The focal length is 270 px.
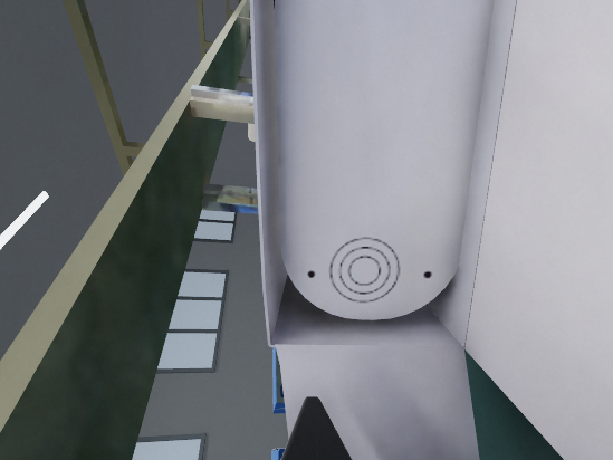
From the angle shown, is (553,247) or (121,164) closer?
(553,247)

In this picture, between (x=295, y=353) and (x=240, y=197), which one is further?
(x=240, y=197)

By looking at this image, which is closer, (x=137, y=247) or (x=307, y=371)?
(x=307, y=371)

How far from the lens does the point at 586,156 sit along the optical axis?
65 millimetres

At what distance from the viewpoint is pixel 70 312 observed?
26.3cm

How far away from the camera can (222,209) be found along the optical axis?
885 mm

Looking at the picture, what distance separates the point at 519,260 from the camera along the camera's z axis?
3.33 inches

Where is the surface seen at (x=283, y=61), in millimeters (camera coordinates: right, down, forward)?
(-9, -62, 103)

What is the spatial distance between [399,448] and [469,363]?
17.4 cm

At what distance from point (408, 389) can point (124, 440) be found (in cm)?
49.5

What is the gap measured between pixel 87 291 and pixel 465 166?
0.359m

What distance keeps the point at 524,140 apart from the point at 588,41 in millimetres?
25

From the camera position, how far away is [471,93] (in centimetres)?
10.5

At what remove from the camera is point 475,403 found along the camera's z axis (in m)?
0.222

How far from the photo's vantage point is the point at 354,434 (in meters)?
0.099

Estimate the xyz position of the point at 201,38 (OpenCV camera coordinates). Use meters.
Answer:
(-0.602, -1.085, 1.597)

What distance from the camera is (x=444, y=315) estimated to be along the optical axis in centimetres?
12.9
